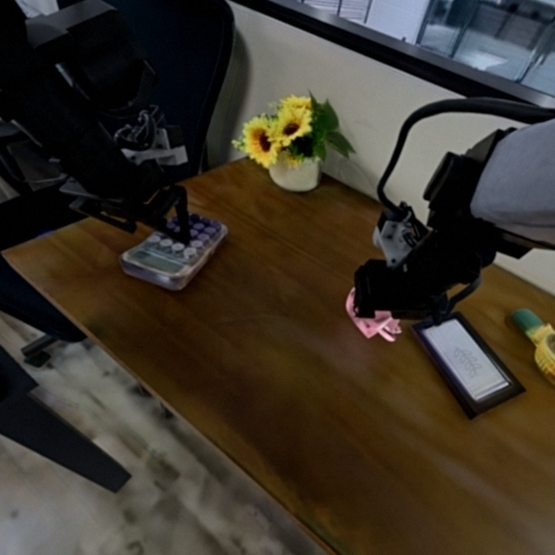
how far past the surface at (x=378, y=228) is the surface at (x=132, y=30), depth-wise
That's about 44.3 centimeters.
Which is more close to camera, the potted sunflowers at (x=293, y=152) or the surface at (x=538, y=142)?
It's the surface at (x=538, y=142).
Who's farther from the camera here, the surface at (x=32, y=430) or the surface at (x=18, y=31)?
The more distant is the surface at (x=32, y=430).
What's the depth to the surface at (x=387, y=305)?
Its depth is about 32.3 centimeters.
